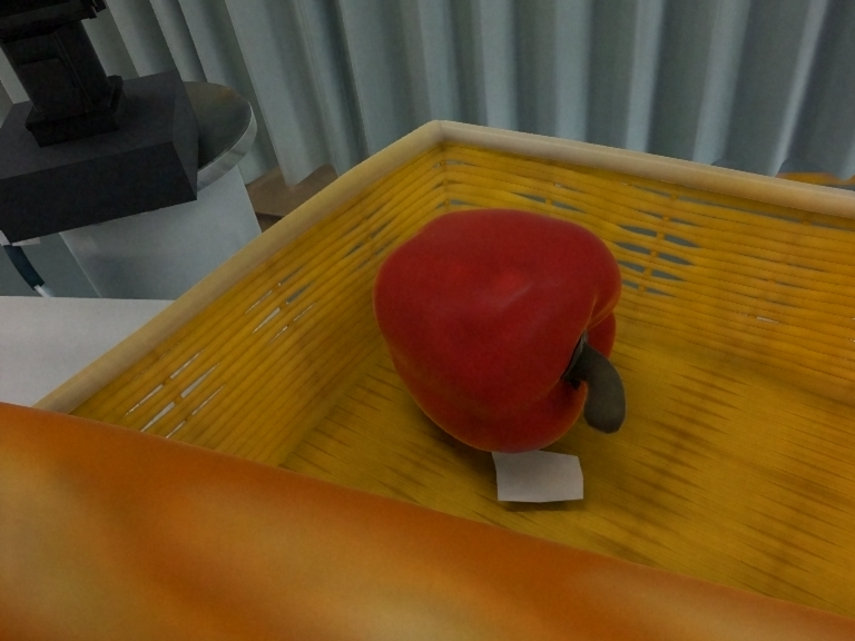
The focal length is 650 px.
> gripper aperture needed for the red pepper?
71 mm
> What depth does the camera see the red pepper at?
163 mm
